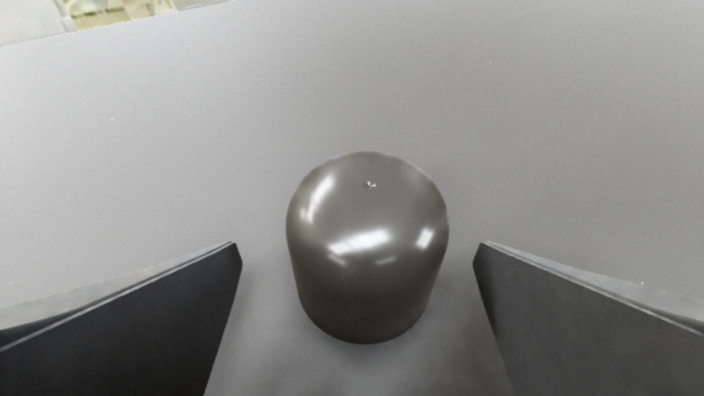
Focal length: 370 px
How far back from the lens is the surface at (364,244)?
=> 9.5cm
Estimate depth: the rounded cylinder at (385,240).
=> 9.6cm
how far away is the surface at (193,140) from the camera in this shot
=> 19.7cm
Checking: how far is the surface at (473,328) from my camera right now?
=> 13.2cm
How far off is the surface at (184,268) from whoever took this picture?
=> 7.9cm
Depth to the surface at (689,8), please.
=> 31.0cm
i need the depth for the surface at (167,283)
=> 7.3cm
